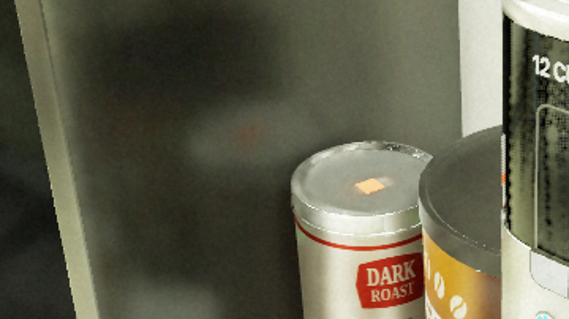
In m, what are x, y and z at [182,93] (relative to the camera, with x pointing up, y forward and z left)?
(0.036, 0.707, 0.056)

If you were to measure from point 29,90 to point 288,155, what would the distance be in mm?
649

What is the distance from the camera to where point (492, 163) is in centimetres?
71.4

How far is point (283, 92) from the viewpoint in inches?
29.95

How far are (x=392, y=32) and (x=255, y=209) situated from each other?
145mm

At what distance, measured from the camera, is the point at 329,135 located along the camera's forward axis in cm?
80.0

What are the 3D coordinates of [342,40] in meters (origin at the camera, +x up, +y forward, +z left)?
(0.073, 0.782, -0.035)

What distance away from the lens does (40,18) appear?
63.5 centimetres

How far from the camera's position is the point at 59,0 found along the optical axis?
0.634 meters

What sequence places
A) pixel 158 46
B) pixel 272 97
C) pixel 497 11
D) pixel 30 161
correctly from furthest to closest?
pixel 30 161 → pixel 497 11 → pixel 272 97 → pixel 158 46

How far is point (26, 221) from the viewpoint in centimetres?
129.1

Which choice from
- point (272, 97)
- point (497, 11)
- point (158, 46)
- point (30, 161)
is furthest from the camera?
point (30, 161)

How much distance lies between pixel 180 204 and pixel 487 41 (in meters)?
0.257

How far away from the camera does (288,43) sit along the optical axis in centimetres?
75.1

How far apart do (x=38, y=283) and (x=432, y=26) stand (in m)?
0.517

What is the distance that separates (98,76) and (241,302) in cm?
19.4

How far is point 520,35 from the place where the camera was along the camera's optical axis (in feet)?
1.340

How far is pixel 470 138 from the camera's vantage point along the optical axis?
0.739 metres

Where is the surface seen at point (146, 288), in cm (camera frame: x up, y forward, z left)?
(-7.3, 73.2, 7.9)

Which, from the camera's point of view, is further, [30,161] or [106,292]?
[30,161]

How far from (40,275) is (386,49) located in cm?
51.5

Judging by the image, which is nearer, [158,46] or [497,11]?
[158,46]
